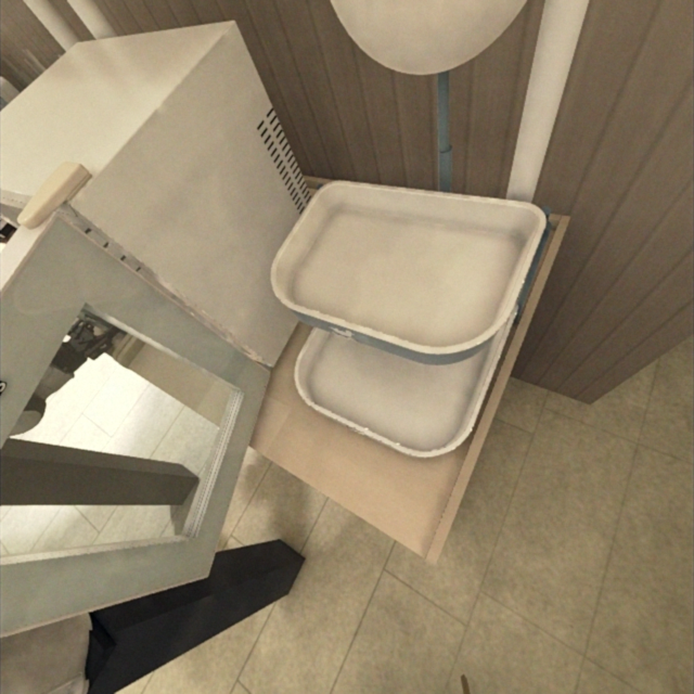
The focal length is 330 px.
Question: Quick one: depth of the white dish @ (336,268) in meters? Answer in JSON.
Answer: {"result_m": 0.524}

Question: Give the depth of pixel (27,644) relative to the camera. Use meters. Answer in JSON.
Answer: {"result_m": 0.492}

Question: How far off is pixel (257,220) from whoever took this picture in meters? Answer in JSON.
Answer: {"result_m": 0.549}

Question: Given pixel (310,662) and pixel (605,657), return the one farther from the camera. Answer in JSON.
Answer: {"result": "pixel (310,662)"}

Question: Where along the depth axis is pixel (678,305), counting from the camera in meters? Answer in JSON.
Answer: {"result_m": 0.718}

